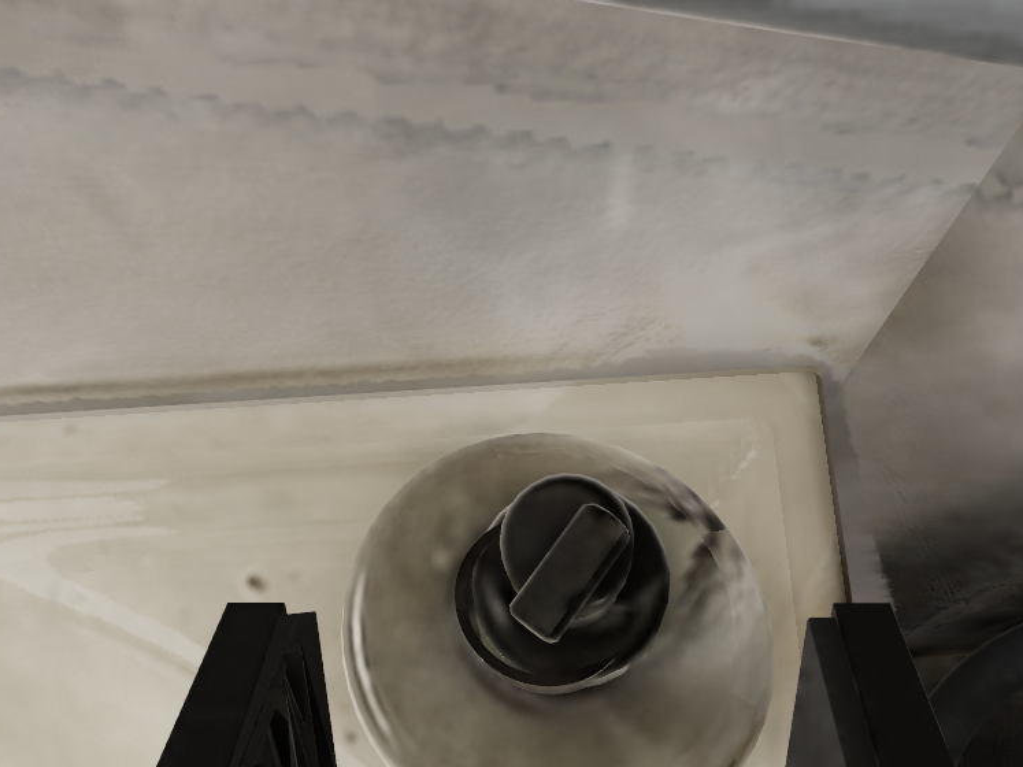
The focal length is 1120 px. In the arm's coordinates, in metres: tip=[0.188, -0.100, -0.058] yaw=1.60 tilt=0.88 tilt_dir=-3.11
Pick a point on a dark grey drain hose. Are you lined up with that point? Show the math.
Dark grey drain hose: pixel (974, 688)
Where the gripper would land if it went straight down: (562, 714)
Gap right in the picture ≈ 0.166 m
Gap up in the picture ≈ 0.031 m
Picture right, in the arm's axes = (cos(yaw), sin(yaw)) = (cos(1.60), sin(1.60)) = (-0.029, 1.000)
Picture up, in the arm's axes = (-sin(yaw), cos(yaw)) = (-1.000, -0.029)
Move = gap right × picture right + gap up × picture up = 0.166 × (-0.029, 1.000) + 0.031 × (-1.000, -0.029) = (-0.036, 0.165) m
Goal = tip + move = (0.188, -0.100) + (-0.036, 0.165) = (0.152, 0.065) m
Length of the move = √((-0.036)² + 0.165²) = 0.169 m
Lined up (within 0.02 m)? 0.169 ≥ 0.02, so no
